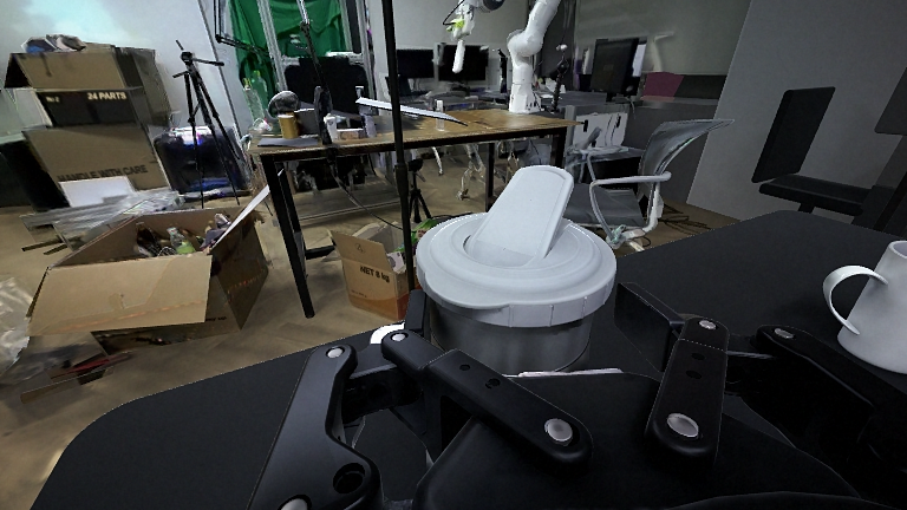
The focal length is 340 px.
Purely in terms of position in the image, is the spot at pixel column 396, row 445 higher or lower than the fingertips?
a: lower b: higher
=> a
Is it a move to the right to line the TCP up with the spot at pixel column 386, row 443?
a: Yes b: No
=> b
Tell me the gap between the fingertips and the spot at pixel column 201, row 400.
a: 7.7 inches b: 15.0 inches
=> b
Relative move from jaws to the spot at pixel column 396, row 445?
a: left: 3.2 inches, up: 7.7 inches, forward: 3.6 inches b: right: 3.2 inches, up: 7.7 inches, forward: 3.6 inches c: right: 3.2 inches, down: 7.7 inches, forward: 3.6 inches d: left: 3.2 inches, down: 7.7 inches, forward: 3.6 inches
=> d
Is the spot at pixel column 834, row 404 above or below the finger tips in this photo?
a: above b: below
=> b
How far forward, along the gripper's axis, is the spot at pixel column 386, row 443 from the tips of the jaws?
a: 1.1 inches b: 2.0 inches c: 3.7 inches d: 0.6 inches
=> c
